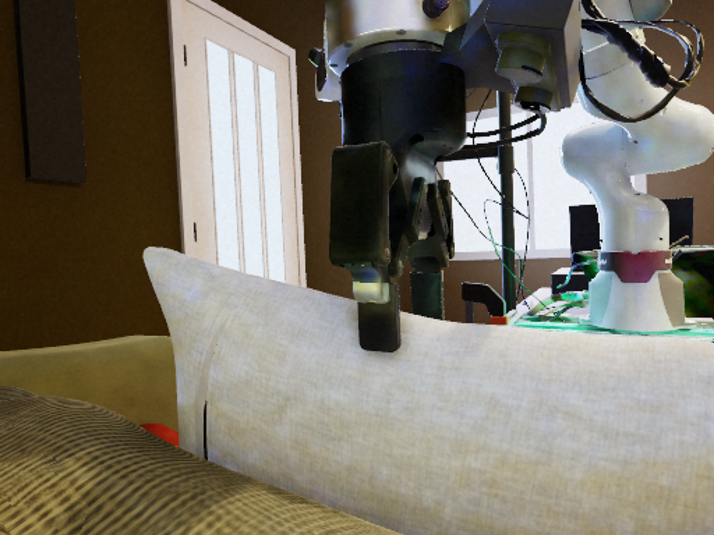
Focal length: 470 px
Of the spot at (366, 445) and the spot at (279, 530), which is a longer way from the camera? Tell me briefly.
The spot at (366, 445) is the more distant one.

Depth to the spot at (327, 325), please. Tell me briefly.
It's roughly 10.7 in from the lens.

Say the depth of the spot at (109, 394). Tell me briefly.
The depth is 39.1 in.

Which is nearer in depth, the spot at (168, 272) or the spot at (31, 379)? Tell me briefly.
The spot at (168, 272), it seems.

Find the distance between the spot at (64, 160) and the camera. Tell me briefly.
63.7 in from the camera.

